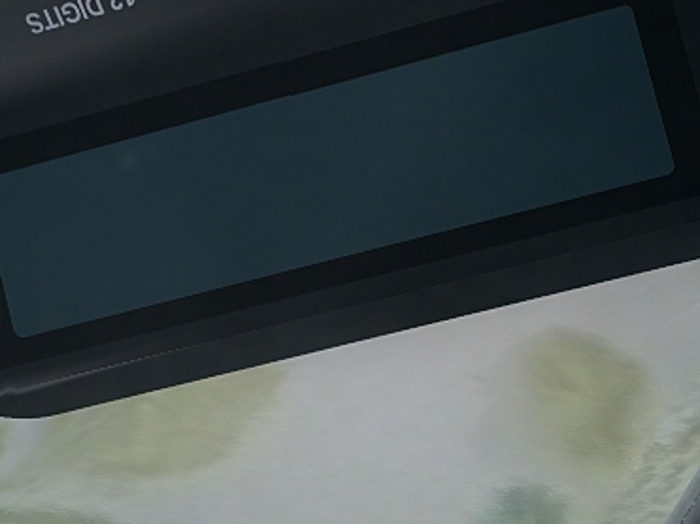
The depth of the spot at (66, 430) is 187mm.
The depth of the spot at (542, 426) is 186mm.
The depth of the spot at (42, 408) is 129mm.
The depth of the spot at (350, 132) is 115mm.
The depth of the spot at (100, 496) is 197mm.
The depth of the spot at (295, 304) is 118mm.
